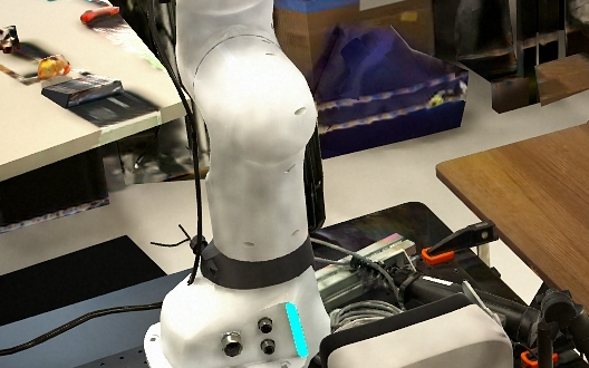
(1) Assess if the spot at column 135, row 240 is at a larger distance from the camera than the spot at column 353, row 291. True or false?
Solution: true
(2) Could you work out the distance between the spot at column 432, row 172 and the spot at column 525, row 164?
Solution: 1.47 m
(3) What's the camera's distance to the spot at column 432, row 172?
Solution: 3.54 m
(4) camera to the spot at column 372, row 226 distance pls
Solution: 1.94 m
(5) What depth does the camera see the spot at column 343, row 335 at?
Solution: 1.44 m
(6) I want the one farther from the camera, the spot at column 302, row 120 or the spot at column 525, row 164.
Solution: the spot at column 525, row 164
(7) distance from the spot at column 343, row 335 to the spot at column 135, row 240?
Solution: 2.00 m
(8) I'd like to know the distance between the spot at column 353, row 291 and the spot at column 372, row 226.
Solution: 0.20 m
